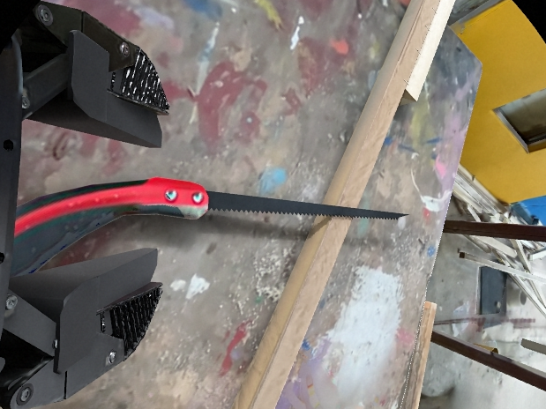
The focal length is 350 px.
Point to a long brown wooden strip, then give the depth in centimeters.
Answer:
(287,314), 31.9 centimeters

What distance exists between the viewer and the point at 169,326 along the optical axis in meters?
0.29

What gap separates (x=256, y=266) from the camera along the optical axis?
0.32 meters

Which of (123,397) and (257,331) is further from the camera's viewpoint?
(257,331)

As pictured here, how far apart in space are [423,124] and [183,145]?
1.054 ft

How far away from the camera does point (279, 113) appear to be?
12.92 inches

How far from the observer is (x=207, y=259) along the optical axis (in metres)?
0.30

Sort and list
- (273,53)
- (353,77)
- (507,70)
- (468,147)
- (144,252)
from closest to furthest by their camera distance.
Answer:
(144,252), (273,53), (353,77), (507,70), (468,147)

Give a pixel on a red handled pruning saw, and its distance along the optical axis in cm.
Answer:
[73,210], 22.8 cm

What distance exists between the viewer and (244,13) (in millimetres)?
304

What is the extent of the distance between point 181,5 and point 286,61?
0.346ft

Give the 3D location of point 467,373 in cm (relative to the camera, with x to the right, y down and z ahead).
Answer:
(84.0, 72.3, 151.1)

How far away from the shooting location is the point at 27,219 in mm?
217

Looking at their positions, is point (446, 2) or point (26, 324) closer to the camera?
point (26, 324)

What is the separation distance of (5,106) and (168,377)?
0.876 ft

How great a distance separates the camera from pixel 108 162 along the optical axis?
25.6 centimetres

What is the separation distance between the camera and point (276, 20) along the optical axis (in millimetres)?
321

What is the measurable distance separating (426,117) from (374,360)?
310 millimetres

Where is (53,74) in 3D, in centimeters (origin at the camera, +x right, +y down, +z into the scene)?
(-6.6, -3.9, 10.4)
